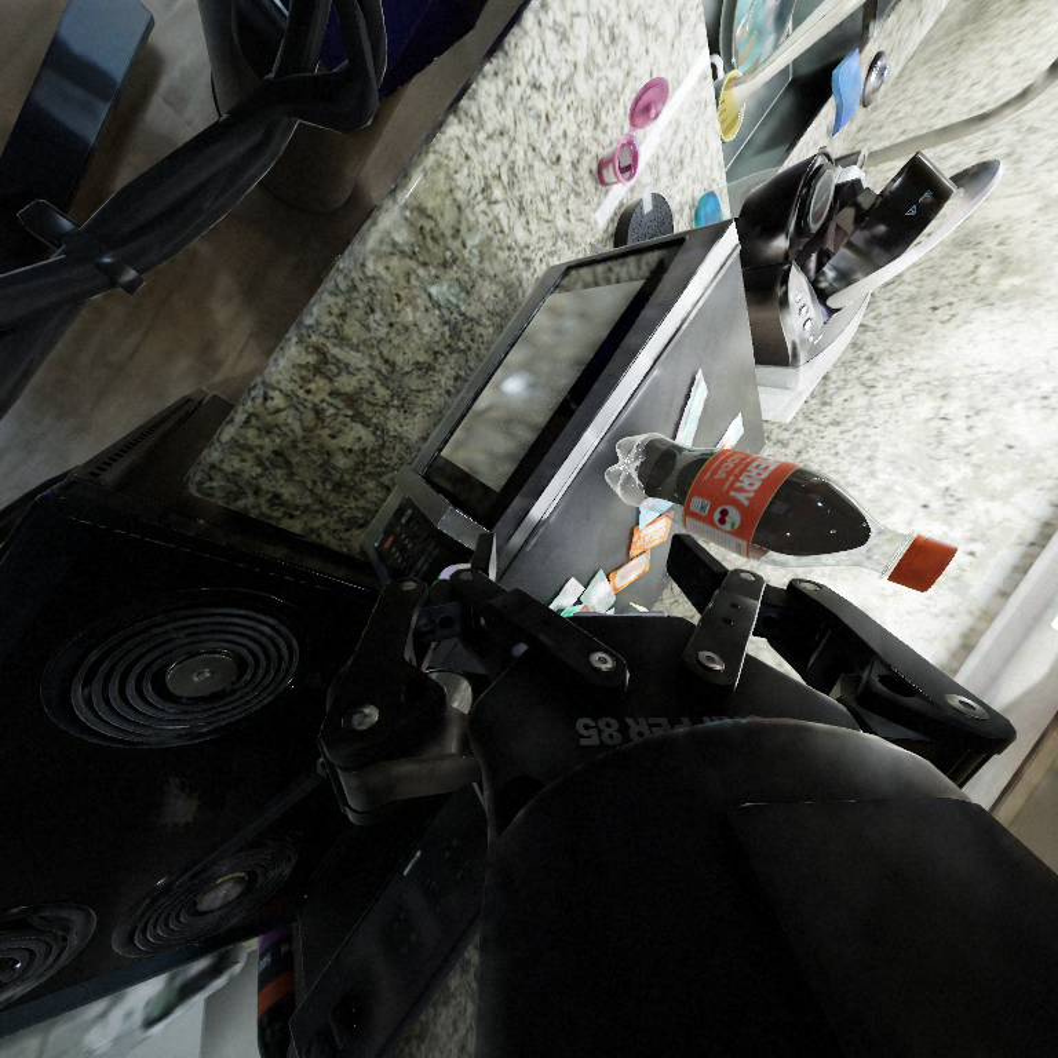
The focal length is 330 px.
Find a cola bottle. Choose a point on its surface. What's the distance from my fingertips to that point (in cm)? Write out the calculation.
Where the fingertips would meet: pixel (579, 539), depth ~ 17.3 cm
Cola bottle: pixel (664, 470), depth ~ 26.6 cm
Ahead = object depth - fingertip depth = 26.6 - 17.3 = 9.3 cm
Right of the fingertips ~ 8.5 cm
Down from the fingertips ~ -5.3 cm
Total distance = sqrt(ahead**2 + right**2 + down**2) = sqrt(9.3**2 + 8.5**2 + (-5.3)**2) = 13.7 cm
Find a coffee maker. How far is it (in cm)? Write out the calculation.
Pixel: (799, 299)
Edge pixels: (789, 167), (891, 277)
Span in the image = sqrt((891 - 789)**2 + (277 - 167)**2) = 150 px
True span ~ 17.0 cm
Depth = focal length * true span / span in the image = 330 * 17.0 / 150 = 37.4 cm
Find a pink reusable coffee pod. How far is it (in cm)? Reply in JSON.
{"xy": [641, 112], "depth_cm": 41.8}
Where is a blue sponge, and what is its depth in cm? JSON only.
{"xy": [847, 79], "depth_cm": 68.0}
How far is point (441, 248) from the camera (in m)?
0.408
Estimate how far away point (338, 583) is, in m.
0.437
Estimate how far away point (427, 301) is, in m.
0.422
